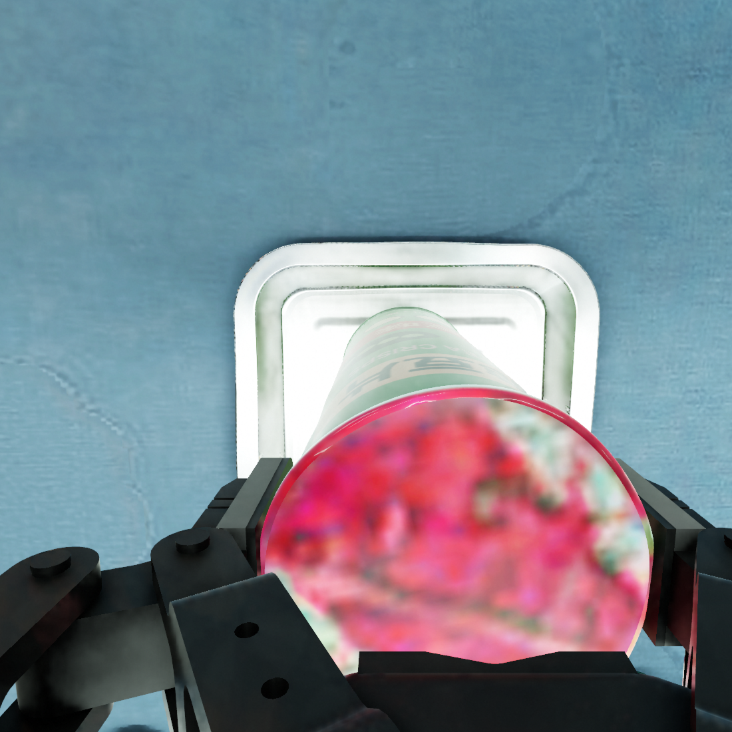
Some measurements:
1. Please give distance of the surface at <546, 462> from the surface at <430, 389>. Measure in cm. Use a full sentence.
The real-world distance between the surface at <546, 462> and the surface at <430, 389> is approximately 2.4 cm.
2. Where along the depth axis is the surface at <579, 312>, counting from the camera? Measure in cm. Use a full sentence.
By my estimate, the surface at <579, 312> is 27.1 cm from the camera.
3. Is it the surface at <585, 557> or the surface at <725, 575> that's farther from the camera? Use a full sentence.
Seen from the camera, of the surface at <585, 557> and the surface at <725, 575> the further one is the surface at <585, 557>.
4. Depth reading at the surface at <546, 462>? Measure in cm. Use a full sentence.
Measured from the camera, the surface at <546, 462> is 9.1 cm away.
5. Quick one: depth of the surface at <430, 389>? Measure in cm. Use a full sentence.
The camera is separated from the surface at <430, 389> by 9.1 cm.
